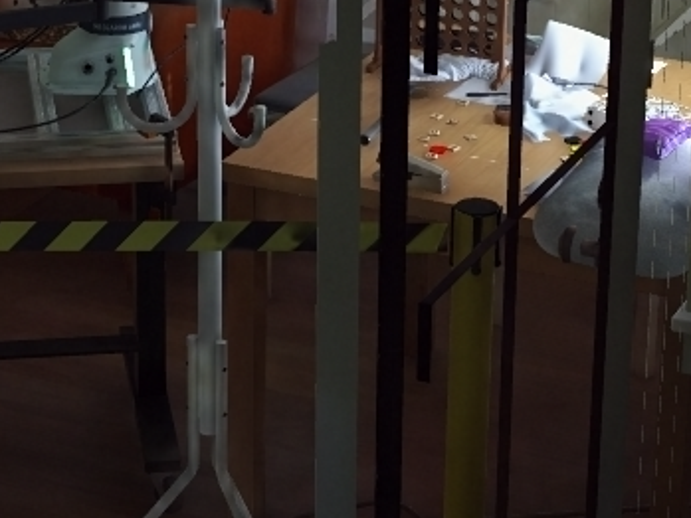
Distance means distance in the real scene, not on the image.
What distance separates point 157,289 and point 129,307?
2.645ft

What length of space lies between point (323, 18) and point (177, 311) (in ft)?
2.81

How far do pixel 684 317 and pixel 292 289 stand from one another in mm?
1899

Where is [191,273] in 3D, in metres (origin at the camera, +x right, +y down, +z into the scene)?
(-0.357, 0.034, 6.023)

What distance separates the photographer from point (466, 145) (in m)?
4.74

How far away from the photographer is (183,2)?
4488 millimetres

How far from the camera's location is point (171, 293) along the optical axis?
5.92 m

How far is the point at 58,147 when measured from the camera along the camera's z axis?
469.8cm

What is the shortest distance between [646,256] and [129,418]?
4.846 ft

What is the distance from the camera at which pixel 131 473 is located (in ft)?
16.83

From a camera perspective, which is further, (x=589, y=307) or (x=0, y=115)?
(x=589, y=307)

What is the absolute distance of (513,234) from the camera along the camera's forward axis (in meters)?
3.19

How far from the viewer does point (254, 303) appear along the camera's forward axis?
15.563 feet

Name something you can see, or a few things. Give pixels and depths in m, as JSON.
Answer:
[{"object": "coat stand", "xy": [200, 82], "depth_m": 4.260}]

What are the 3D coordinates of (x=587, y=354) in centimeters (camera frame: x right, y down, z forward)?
(52.3, 20.8, 565.8)

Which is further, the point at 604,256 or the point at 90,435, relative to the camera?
the point at 90,435

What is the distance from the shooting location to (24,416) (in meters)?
5.35

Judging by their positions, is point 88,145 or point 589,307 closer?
point 88,145
